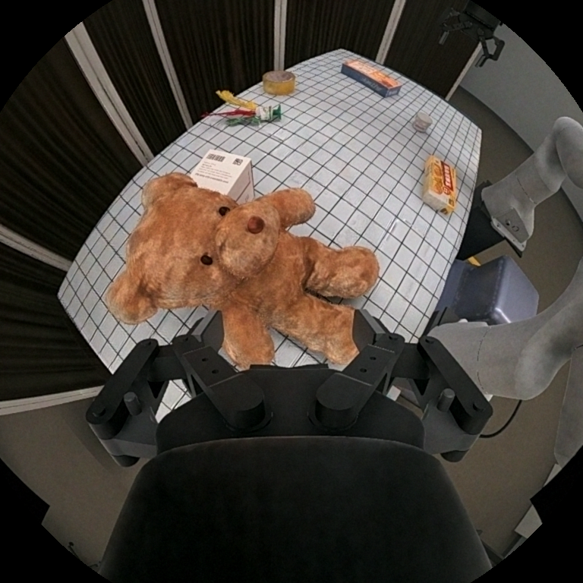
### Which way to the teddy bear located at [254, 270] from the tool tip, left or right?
left

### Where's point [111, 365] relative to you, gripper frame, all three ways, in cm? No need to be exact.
35 cm left, 18 cm down and 16 cm forward

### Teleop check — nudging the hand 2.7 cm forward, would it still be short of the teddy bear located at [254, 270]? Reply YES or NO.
YES

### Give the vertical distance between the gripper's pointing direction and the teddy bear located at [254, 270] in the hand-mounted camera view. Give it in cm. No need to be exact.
2 cm up

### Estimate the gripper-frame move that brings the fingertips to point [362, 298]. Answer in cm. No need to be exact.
13 cm right, 7 cm down and 24 cm forward

